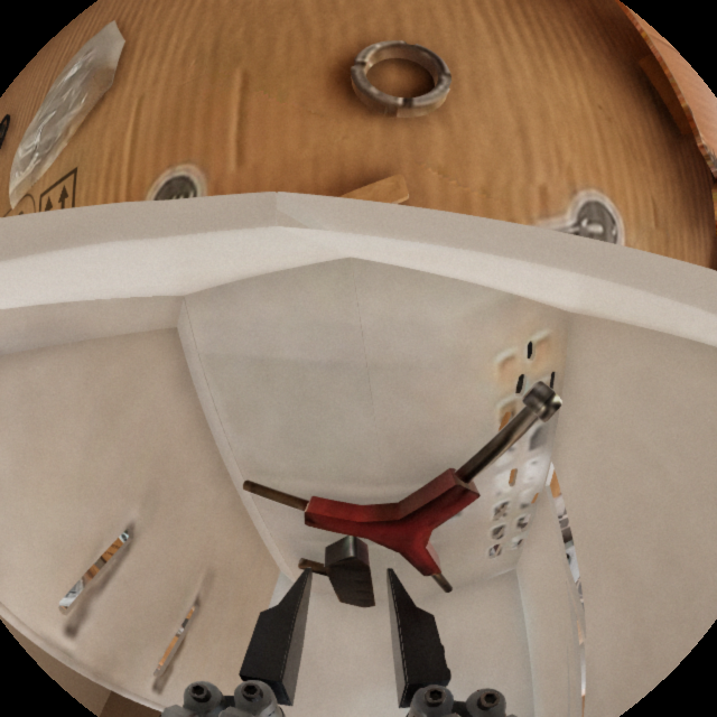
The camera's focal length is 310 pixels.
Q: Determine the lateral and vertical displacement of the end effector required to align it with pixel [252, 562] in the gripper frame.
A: 4.8 cm left, 1.2 cm down
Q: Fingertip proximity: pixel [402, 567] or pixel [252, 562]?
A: Pixel [402, 567]
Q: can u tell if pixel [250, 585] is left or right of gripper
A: Left
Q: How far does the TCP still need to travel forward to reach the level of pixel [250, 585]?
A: Around 0.6 cm
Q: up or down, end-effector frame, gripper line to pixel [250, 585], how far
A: 2.2 cm down
